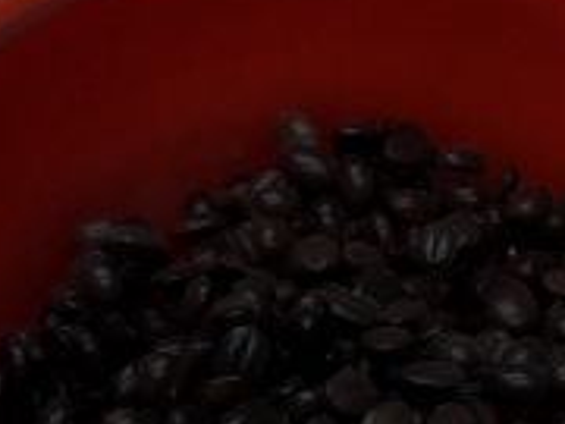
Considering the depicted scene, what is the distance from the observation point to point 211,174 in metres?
0.31

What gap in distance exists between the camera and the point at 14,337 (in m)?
0.26

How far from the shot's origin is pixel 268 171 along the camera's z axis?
0.30 meters

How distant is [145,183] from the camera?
303mm

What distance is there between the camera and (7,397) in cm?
26.4

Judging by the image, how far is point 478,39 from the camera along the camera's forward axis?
11.59 inches

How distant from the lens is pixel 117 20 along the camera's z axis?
0.951ft

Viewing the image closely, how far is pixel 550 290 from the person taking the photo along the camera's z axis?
0.856 ft

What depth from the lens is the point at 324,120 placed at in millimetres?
309
